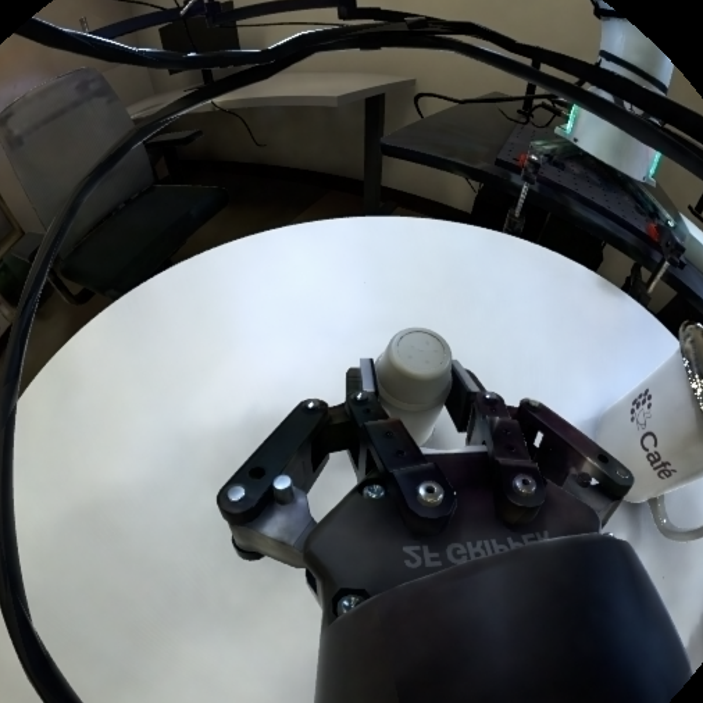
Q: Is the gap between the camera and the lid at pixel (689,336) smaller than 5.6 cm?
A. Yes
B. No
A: B. No
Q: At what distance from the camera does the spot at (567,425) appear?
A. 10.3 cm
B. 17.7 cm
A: A. 10.3 cm
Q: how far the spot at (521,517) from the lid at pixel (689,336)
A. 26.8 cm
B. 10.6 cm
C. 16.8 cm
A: C. 16.8 cm
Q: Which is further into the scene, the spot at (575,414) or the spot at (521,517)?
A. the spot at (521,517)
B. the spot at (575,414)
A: B. the spot at (575,414)
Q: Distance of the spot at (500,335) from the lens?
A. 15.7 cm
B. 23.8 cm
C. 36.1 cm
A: B. 23.8 cm
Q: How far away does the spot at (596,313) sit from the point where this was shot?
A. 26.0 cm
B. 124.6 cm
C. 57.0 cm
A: A. 26.0 cm
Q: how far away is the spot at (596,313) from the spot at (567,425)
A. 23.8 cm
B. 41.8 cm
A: A. 23.8 cm
